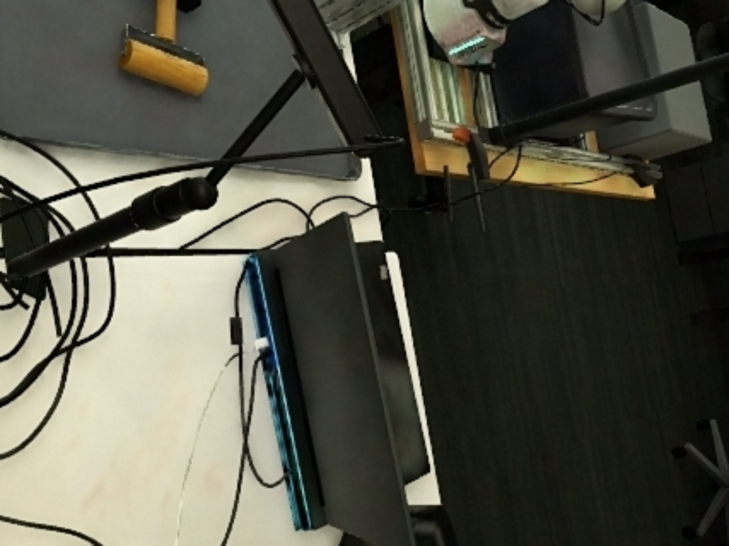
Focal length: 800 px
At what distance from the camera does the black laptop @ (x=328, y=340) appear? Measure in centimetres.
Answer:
About 100.0 centimeters
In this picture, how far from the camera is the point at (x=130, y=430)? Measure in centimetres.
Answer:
About 96.0 centimeters
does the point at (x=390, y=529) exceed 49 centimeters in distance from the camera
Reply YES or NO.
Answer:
YES
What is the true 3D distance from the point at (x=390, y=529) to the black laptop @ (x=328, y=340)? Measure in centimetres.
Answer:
About 23.8 centimeters
